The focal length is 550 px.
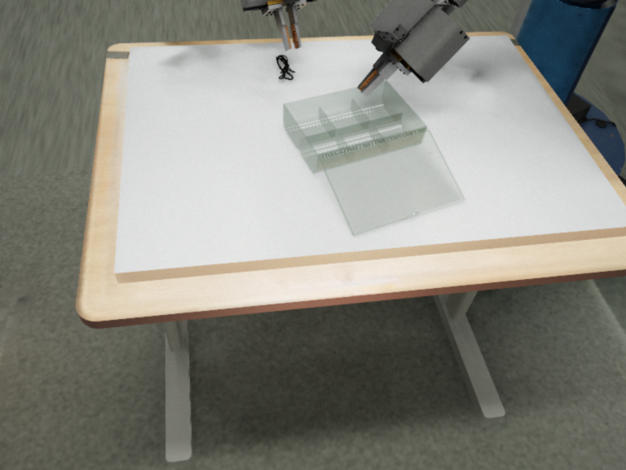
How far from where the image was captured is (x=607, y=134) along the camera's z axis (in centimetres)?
147.3

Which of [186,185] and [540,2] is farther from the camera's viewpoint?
[540,2]

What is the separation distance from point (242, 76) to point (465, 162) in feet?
1.307

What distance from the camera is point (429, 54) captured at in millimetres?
788

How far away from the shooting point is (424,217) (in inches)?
29.97

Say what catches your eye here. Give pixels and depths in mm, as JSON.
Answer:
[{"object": "clear divided box", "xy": [358, 133], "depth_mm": 852}]

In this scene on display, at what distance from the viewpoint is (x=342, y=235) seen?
729 mm

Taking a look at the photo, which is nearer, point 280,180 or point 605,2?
point 280,180

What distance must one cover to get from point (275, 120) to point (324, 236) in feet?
0.804

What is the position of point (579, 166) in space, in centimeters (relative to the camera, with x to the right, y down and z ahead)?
(40.6, -10.5, 85.6)

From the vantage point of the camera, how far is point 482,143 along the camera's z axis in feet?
2.867

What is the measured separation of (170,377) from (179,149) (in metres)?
0.590

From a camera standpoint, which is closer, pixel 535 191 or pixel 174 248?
pixel 174 248

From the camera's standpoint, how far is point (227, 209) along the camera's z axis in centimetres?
74.2

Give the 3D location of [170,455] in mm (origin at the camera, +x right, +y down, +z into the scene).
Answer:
(-283, 437, 1087)

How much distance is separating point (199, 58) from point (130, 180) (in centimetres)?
31.5

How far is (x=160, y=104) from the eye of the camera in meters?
0.875

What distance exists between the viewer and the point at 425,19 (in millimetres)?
802
